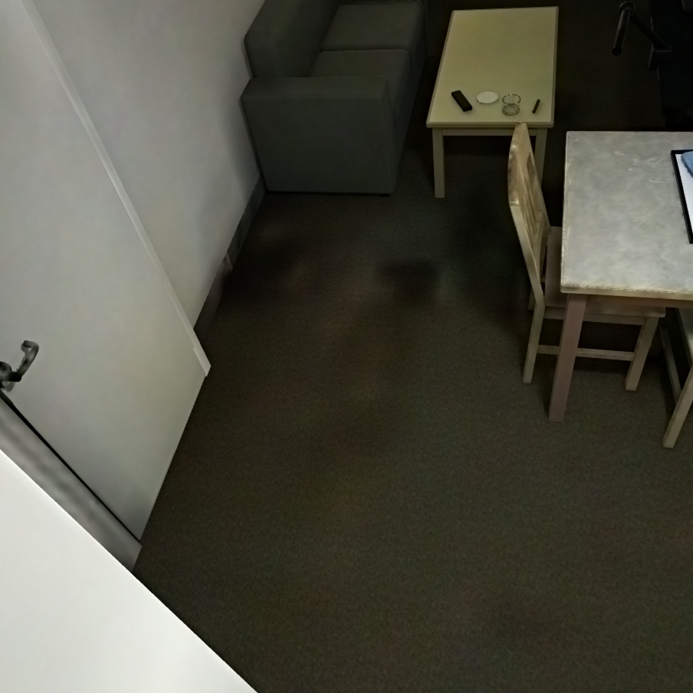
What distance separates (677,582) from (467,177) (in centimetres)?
216.4

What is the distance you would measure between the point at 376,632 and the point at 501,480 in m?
0.684

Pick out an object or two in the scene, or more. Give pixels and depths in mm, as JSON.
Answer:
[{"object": "chair", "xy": [520, 172], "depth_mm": 2137}]

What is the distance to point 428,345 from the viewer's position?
284.3cm

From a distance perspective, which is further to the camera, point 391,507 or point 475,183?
point 475,183

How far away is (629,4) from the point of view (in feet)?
7.972

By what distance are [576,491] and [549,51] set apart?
2.182 meters

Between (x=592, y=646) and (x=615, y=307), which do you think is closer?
(x=592, y=646)

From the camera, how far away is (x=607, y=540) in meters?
2.227

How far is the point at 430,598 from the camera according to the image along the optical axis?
7.186ft

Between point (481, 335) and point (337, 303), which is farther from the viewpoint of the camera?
point (337, 303)

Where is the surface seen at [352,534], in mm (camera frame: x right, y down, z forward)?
(21, 658, 2365)

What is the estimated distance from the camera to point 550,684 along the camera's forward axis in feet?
6.516

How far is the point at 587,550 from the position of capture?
221.6cm

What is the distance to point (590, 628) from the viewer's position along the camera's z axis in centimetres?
206.6

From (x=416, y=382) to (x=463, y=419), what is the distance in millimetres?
254

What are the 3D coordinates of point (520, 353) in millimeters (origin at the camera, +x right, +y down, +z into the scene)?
(707, 29, 2749)

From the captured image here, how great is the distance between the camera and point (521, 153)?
218.8 centimetres
